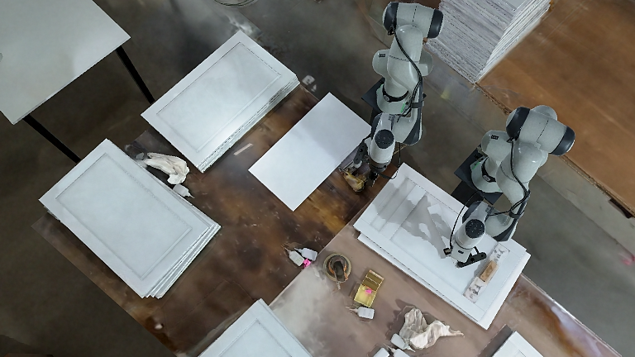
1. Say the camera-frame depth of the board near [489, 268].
around 2.12 meters
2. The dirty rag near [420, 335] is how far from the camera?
around 2.02 meters
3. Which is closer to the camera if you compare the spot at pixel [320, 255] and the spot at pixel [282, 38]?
the spot at pixel [320, 255]
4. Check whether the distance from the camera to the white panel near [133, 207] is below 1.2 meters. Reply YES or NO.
NO
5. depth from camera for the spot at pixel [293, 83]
around 2.46 meters
